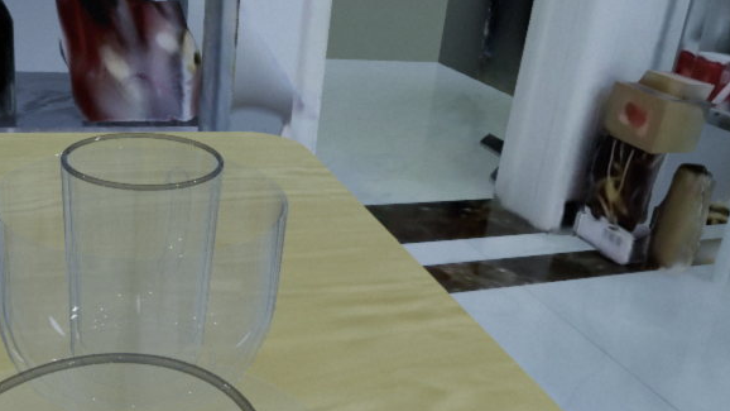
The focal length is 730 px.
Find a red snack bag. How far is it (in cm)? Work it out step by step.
Pixel: (125, 57)
Endpoints: (60, 53), (199, 53)
Apparent span = 199 - 60 = 139 px
True span ≈ 22.7 cm
Depth = focal length · true span / apparent span = 730 · 22.7 / 139 = 119.2 cm
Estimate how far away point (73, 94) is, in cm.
120.9
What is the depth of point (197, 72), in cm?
129.9
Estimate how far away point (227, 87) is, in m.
1.256
